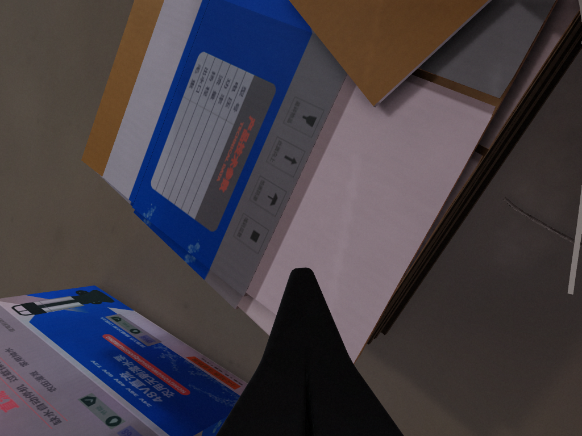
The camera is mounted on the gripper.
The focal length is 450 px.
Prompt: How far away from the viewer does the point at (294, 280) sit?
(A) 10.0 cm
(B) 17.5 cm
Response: A

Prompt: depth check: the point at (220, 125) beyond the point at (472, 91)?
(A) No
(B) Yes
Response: B

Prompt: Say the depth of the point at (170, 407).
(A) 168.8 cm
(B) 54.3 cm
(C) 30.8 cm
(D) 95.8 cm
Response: B

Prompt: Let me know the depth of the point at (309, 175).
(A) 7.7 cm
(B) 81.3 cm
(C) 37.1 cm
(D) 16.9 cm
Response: C

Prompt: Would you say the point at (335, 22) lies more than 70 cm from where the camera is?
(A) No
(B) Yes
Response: A

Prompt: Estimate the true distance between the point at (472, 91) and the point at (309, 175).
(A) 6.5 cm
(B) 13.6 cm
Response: B

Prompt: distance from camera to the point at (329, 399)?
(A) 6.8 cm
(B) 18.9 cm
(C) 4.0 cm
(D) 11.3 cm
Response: A

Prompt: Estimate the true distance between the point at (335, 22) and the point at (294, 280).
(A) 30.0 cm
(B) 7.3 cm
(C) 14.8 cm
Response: A

